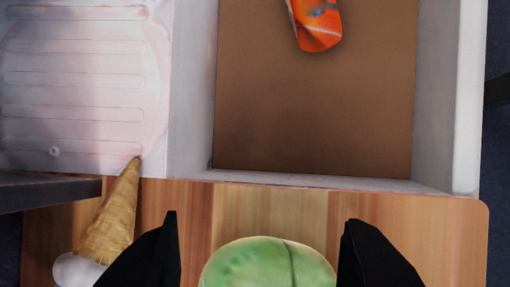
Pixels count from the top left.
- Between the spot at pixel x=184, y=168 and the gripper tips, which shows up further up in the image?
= the spot at pixel x=184, y=168
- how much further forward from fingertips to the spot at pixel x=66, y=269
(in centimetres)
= 4
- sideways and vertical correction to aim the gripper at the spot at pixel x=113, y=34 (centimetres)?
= left by 8; up by 5
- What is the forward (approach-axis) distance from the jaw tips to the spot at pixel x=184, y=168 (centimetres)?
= 12
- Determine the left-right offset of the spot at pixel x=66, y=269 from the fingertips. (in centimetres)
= left by 9
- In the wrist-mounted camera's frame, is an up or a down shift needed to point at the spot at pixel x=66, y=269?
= down
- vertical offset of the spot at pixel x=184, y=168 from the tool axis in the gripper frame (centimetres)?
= down by 3
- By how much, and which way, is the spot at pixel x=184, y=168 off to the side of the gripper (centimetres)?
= left by 4
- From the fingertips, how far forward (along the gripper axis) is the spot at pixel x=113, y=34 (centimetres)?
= 12
